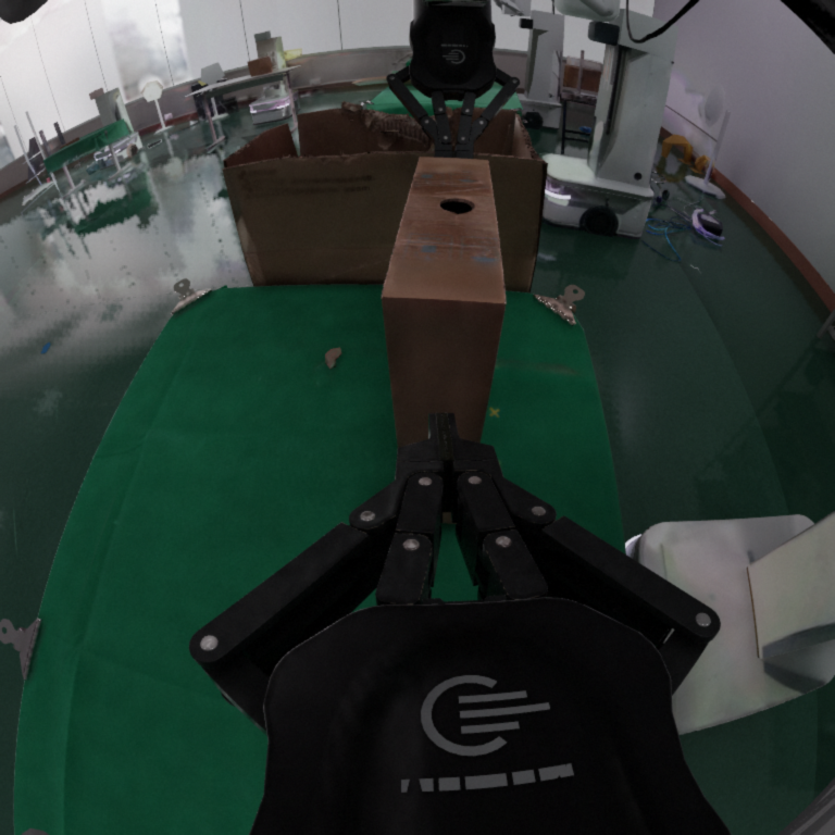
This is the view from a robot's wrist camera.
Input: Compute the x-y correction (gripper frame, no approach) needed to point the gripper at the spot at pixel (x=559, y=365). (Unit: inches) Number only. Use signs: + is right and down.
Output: [6.3, 2.8]
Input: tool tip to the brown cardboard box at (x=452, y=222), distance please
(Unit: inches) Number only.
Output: 4.5
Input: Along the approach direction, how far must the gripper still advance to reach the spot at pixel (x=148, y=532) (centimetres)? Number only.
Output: 11.5
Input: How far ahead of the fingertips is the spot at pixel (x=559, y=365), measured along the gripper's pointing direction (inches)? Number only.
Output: 11.7
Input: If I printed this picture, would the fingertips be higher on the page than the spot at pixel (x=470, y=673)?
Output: Yes
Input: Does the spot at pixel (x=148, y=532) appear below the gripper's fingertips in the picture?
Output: Yes
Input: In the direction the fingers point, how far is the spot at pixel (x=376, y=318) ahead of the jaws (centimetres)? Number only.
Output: 37.3
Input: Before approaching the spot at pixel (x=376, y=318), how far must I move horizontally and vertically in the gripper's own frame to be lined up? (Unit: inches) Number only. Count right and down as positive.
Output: [-2.4, 1.4]
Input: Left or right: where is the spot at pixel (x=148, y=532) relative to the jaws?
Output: left
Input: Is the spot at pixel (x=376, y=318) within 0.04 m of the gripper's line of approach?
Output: No
